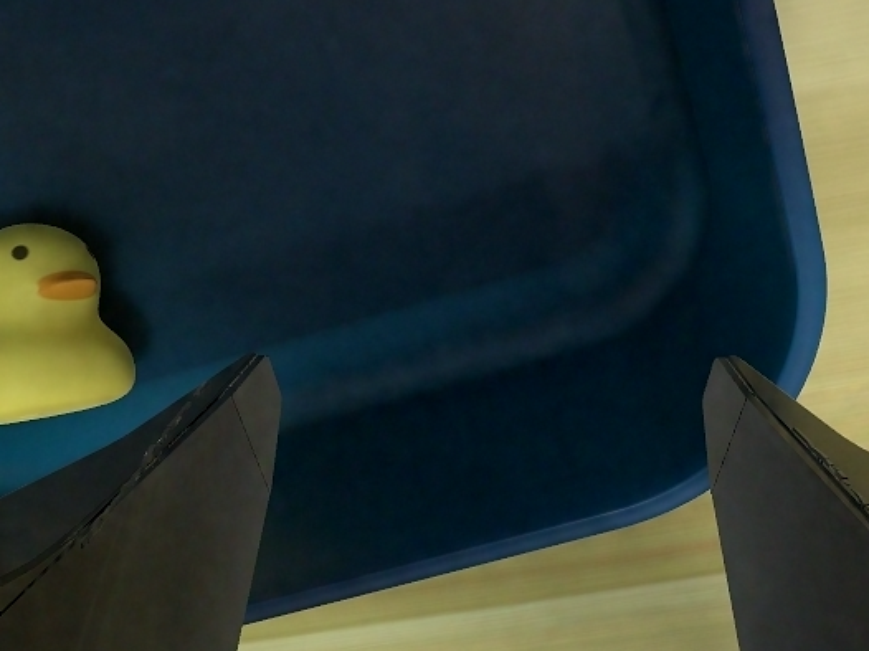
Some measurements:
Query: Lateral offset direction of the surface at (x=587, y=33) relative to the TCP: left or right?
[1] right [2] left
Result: 1
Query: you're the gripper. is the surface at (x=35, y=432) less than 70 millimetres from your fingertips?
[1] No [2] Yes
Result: 1
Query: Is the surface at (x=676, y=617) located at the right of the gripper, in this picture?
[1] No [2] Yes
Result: 2
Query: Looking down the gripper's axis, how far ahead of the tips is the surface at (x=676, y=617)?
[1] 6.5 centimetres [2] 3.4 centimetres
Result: 2
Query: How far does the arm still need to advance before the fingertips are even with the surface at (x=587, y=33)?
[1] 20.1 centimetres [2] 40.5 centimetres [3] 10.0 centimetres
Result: 3
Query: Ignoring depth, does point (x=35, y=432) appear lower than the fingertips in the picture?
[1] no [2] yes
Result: 2
